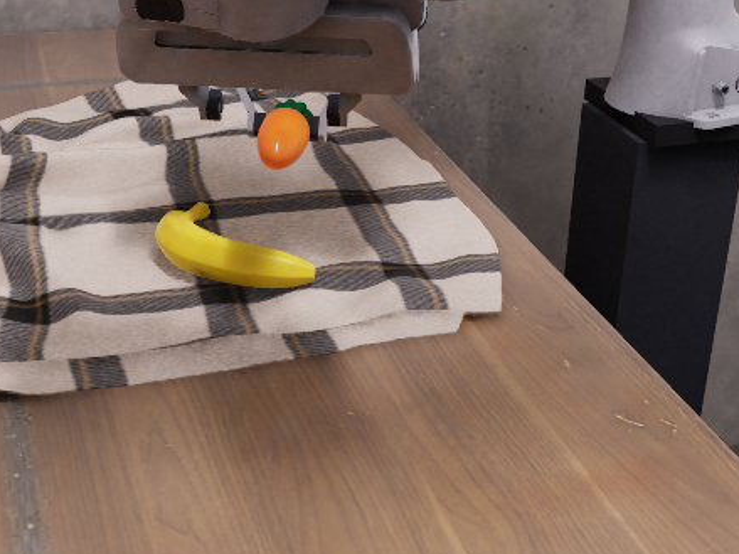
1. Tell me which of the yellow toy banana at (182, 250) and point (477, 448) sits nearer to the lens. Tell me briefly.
Point (477, 448), it seems.
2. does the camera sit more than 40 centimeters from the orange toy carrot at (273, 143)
Yes.
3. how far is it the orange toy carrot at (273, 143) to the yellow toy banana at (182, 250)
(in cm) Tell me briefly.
roughly 14.9 centimeters
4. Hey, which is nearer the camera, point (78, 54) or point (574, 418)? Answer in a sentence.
Point (574, 418) is closest.
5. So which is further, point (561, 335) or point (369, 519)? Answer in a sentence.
Point (561, 335) is the farther one.
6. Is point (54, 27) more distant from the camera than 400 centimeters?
No.
